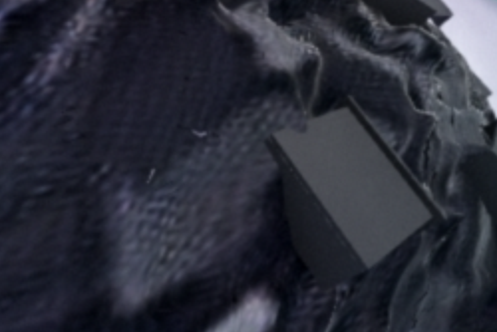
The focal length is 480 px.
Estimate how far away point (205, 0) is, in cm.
7.2
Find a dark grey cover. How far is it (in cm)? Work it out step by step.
Position in the image: (356, 211)
Edges: (306, 133), (385, 255)
Span in the image = √((385 - 306)² + (255 - 133)²) = 145 px
Actual span ≈ 1.9 cm
Distance from the camera = focal length × actual span / span in the image = 480 × 1.9 / 145 = 6.3 cm
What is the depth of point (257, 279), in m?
0.065
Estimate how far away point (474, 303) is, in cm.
9.1
